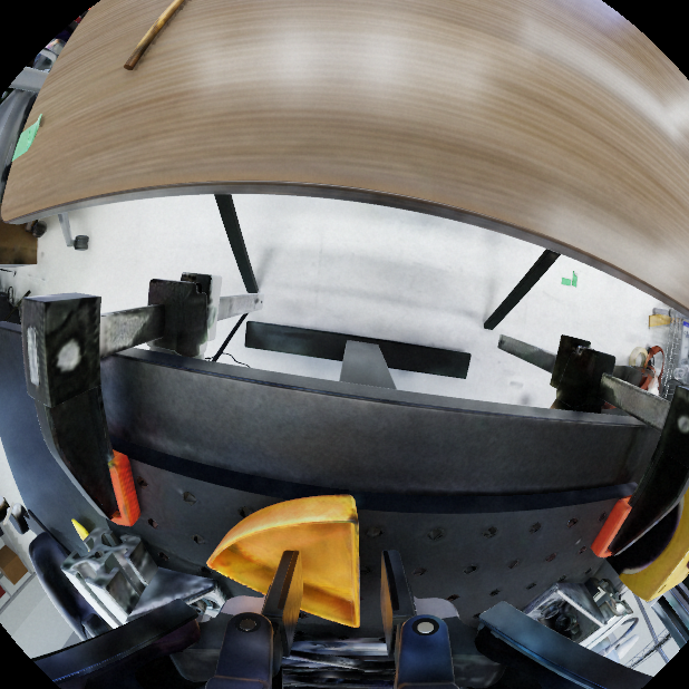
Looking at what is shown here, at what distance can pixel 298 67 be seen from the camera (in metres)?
0.09

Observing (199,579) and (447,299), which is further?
(447,299)

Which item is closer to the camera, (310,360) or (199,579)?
(199,579)

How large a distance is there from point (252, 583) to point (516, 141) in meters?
0.21

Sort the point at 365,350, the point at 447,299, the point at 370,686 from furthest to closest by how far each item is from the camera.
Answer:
the point at 447,299, the point at 365,350, the point at 370,686

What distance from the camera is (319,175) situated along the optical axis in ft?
0.32

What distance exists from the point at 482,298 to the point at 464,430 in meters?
0.78

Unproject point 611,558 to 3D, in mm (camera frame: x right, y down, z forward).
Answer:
(186, 145, 111)

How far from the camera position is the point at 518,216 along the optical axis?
96 millimetres

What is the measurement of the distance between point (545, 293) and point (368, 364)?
0.65 metres

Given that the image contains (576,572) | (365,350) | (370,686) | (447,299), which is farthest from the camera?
(447,299)

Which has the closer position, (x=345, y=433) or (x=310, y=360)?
(x=345, y=433)

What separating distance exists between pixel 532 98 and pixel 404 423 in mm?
155

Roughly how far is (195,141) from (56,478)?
217 mm

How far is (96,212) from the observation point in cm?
76.7

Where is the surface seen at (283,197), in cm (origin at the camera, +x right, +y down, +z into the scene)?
(-16.8, -40.5, 75.7)

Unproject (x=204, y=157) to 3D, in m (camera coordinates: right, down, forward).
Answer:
(-0.055, -0.075, 0.095)

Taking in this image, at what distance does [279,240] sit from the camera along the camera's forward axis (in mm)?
776

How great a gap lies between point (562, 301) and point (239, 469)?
998mm

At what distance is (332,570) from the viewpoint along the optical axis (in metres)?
0.10

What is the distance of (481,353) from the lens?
2.643ft

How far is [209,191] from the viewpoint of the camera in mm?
106

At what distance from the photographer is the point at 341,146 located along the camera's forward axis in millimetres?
94
